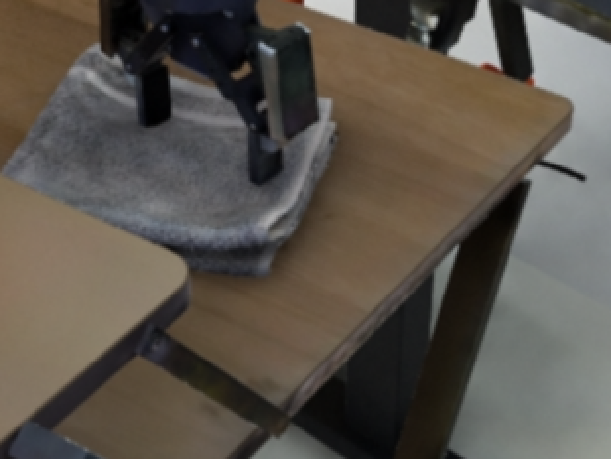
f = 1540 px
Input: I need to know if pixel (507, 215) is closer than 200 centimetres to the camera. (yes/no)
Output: Yes
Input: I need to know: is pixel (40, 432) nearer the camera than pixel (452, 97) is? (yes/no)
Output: Yes
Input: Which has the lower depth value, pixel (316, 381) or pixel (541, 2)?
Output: pixel (316, 381)
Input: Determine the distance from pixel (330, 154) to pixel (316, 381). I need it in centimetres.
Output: 19.3
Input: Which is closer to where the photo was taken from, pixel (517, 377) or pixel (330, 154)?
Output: pixel (330, 154)
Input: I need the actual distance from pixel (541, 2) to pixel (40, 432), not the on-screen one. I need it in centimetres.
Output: 64.9
